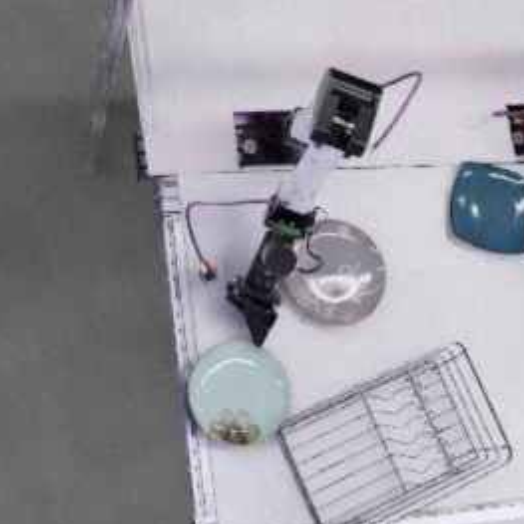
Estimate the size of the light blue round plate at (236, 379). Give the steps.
True span ≈ 19.9 cm
Edge pixels: (239, 340), (239, 446)
Span in pixels = 446 - 340 = 106 px
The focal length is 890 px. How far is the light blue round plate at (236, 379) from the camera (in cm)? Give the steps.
Depth = focal length × true span / span in pixels = 890 × 19.9 / 106 = 167.1 cm
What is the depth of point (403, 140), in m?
1.864
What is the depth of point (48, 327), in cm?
239.1
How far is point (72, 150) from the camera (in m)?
2.496
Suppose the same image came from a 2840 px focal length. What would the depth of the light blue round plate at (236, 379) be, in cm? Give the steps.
Depth = focal length × true span / span in pixels = 2840 × 19.9 / 106 = 533.2 cm
